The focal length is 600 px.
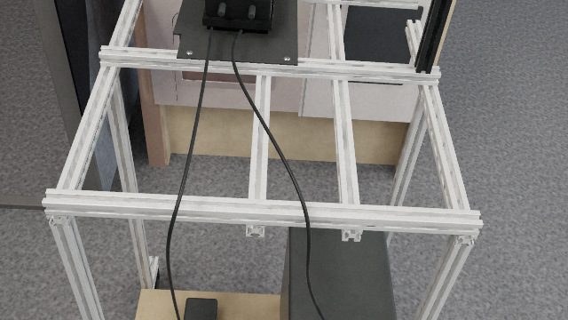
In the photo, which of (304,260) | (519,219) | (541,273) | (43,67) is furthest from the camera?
(43,67)

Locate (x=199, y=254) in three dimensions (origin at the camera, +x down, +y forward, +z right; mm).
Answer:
(214, 1349, -192)

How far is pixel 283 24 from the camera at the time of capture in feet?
2.827

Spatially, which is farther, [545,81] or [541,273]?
[545,81]

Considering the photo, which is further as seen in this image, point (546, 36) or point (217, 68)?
point (546, 36)

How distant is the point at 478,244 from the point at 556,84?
2.455 feet

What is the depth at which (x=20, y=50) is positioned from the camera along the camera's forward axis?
5.988ft

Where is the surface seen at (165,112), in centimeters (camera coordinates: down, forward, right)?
(-11.5, 144.1, -28.6)

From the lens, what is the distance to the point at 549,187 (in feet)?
5.148

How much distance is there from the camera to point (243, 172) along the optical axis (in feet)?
5.027

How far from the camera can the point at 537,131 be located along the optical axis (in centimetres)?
172.2

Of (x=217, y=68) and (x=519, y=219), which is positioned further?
(x=519, y=219)

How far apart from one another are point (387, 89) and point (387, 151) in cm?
25.7

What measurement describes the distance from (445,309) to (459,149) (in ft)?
1.696

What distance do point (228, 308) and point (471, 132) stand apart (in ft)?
2.994

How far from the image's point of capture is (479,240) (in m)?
1.430

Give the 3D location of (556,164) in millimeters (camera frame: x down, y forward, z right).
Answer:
(11, 1632, 747)

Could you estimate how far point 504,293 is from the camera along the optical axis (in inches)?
52.38

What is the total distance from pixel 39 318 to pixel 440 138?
907mm

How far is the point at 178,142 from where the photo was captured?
1536 millimetres

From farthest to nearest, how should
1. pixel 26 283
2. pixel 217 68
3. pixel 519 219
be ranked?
pixel 519 219, pixel 26 283, pixel 217 68

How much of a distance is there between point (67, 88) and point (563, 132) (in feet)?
4.451

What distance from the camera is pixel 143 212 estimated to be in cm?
62.9
